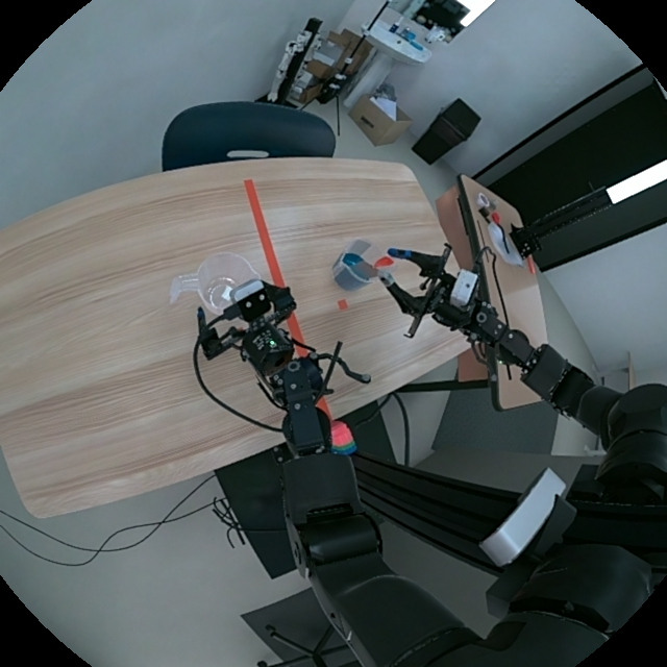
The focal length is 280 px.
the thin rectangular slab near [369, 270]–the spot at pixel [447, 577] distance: 843 mm
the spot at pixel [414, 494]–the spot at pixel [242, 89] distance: 2090 mm
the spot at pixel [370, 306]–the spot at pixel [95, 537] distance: 1470 mm
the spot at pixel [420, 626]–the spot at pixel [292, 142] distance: 865 mm
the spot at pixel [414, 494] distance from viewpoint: 280 mm
